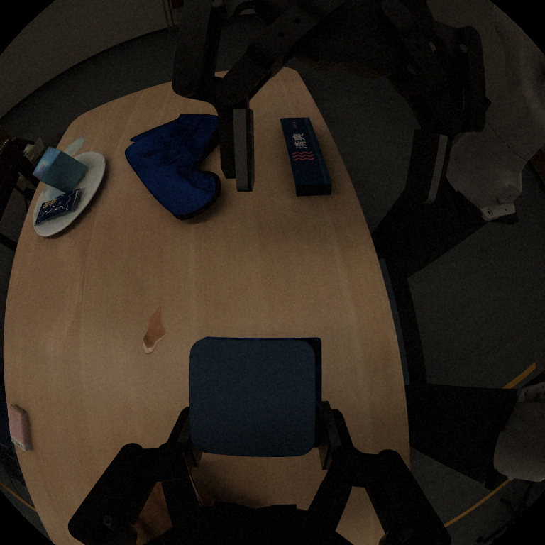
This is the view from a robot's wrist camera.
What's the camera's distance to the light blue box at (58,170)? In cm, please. Approximately 29.5 cm.
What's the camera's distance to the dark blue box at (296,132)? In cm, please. Approximately 34.5 cm.
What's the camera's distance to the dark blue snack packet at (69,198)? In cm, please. Approximately 32.0 cm.
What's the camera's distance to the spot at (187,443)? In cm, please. Approximately 8.8 cm.
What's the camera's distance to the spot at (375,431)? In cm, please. Approximately 23.0 cm.
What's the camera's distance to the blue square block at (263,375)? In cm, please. Approximately 10.2 cm.
